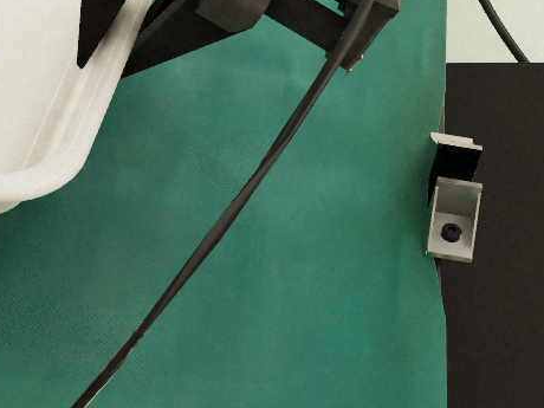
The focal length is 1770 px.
- Guess how far the spot at (496, 47) is from the lens.
- Approximately 99.0 centimeters.
- The spot at (24, 163) is how far from the camera?
- Approximately 68.6 centimeters.
- Tell me the distance from the viewpoint to the spot at (224, 109).
- Approximately 78.7 centimeters.
- I want to know how far the cable @ (485, 4) is from the camera.
- Approximately 94.8 centimeters.
